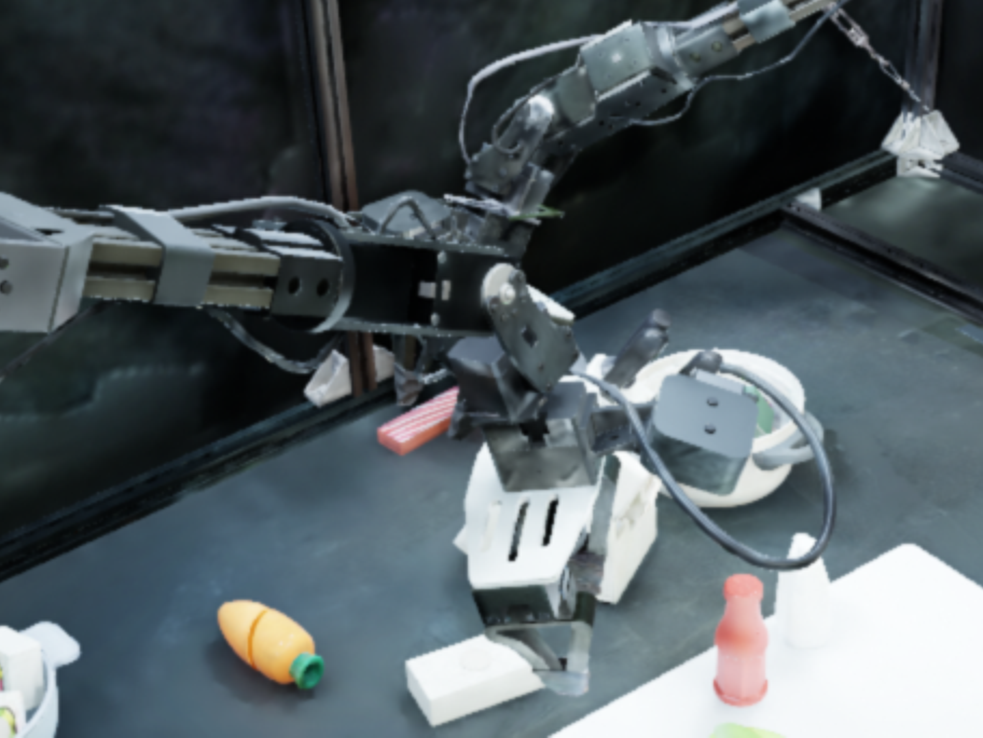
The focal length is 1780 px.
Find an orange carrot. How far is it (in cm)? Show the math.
Location: (272, 650)
Endpoints: (254, 628), (318, 679)
Size in the image = sqrt((318 - 254)**2 + (679 - 628)**2) = 82 px
Physical size ~ 4.7 cm
Distance = focal length * physical size / size in the image = 1780 * 4.7 / 82 = 102.0 cm
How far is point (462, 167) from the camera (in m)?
1.276
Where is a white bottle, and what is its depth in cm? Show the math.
Location: (809, 633)
Endpoints: (776, 603), (829, 603)
Size in the image = 829 - 776 = 53 px
Physical size ~ 3.2 cm
Distance = focal length * physical size / size in the image = 1780 * 3.2 / 53 = 107.5 cm
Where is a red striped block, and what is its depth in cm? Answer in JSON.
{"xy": [427, 424], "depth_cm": 124.4}
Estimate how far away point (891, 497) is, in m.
1.164
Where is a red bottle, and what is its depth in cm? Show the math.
Location: (734, 629)
Endpoints: (715, 639), (769, 642)
Size in the image = sqrt((769 - 715)**2 + (642 - 639)**2) = 54 px
Physical size ~ 2.9 cm
Distance = focal length * physical size / size in the image = 1780 * 2.9 / 54 = 95.6 cm
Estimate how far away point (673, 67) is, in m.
1.156
